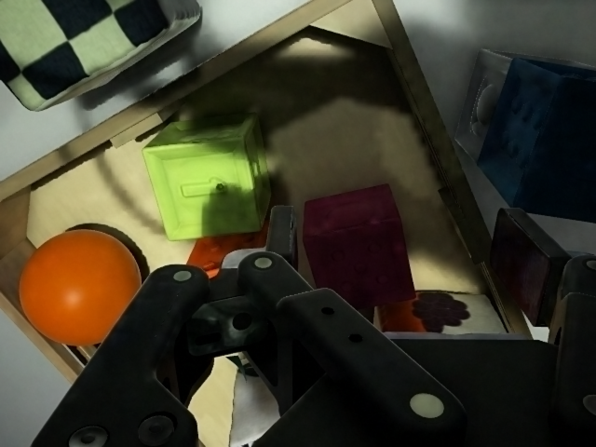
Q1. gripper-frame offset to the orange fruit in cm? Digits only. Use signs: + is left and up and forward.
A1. 14.7, -7.7, 8.7

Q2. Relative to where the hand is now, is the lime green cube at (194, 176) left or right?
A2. left

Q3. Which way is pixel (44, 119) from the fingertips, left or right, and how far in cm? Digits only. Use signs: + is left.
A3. 19.0

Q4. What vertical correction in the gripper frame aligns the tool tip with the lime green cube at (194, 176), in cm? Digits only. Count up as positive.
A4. -1.5

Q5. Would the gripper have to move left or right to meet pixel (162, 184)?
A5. left

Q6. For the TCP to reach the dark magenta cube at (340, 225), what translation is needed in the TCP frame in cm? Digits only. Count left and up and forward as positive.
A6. 0.9, -4.7, 9.7

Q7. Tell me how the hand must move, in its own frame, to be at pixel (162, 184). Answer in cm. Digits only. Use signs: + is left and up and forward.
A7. 10.5, -1.9, 8.8

